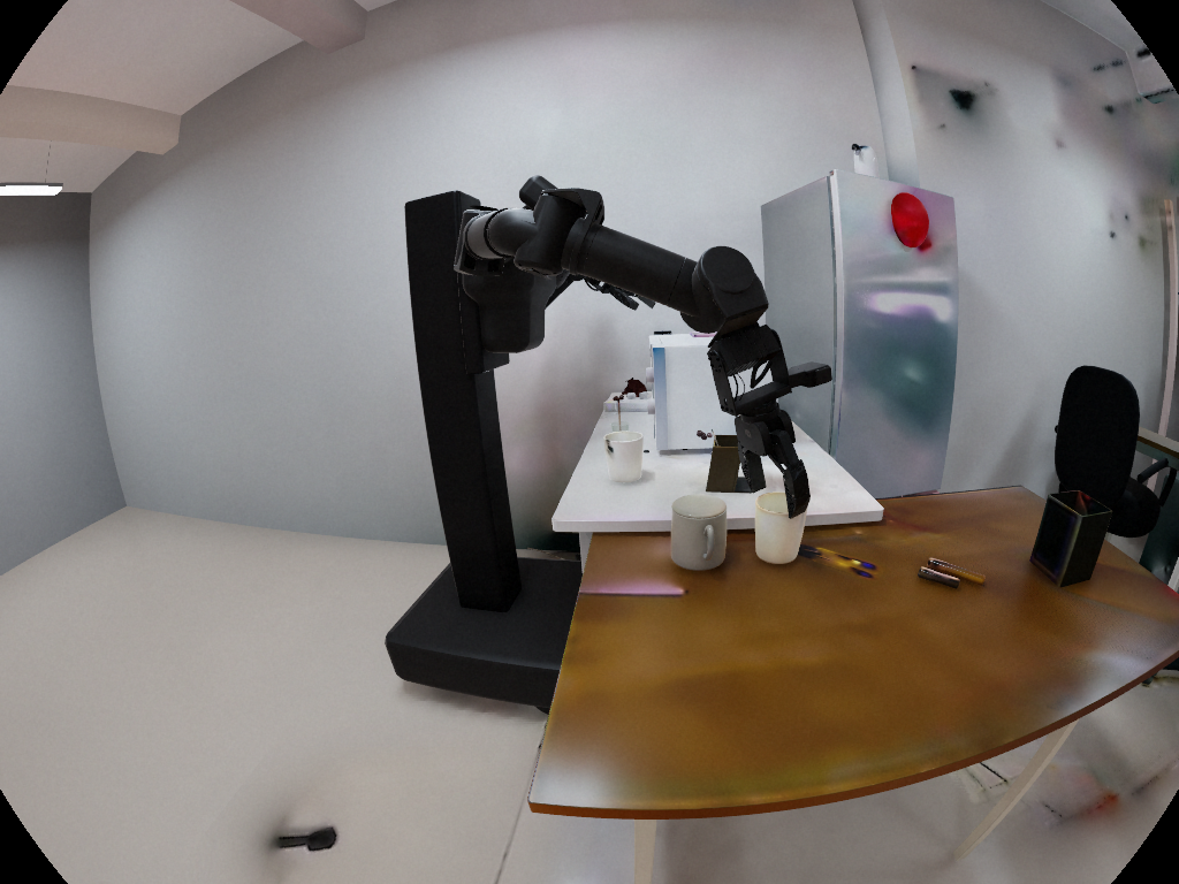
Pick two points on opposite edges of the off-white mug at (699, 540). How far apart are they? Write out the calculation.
Physical size ≈ 8.2 cm
Edge pixels: (671, 540), (726, 540)
Apparent size = 726 - 671 = 55 px
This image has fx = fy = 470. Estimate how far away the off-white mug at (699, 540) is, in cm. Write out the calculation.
Distance = focal length * physical size / apparent size = 470 * 8.2 / 55 = 70.1 cm
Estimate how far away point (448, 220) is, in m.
1.034
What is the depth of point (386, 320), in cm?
200.5
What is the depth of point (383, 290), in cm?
196.6
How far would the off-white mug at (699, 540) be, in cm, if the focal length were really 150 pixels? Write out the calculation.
Distance = focal length * physical size / apparent size = 150 * 8.2 / 55 = 22.4 cm
